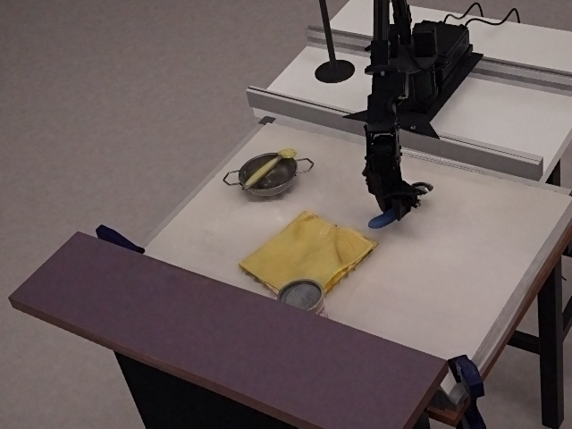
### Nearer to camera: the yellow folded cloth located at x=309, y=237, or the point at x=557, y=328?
The yellow folded cloth located at x=309, y=237

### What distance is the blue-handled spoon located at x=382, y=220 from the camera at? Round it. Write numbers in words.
One hundred fifty-eight centimetres

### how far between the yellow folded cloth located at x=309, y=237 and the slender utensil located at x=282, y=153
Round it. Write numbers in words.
Twenty centimetres

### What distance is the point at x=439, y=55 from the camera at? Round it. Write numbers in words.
One hundred seventy-nine centimetres

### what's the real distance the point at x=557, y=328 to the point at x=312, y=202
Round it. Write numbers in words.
Sixty-one centimetres

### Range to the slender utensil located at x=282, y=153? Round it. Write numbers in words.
One hundred seventy-seven centimetres

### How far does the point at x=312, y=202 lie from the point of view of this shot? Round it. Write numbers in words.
One hundred seventy-one centimetres

